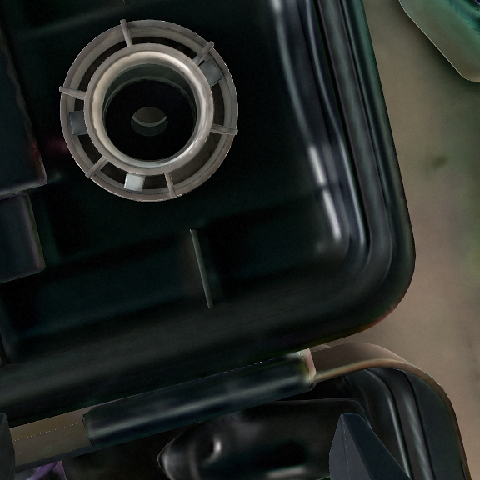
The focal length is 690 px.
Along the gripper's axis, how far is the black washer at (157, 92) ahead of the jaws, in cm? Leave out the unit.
10
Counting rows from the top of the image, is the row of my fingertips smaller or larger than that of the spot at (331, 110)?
Larger.
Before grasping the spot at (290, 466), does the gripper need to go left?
No.
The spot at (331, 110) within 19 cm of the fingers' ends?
Yes.
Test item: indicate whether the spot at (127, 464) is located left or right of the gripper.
left
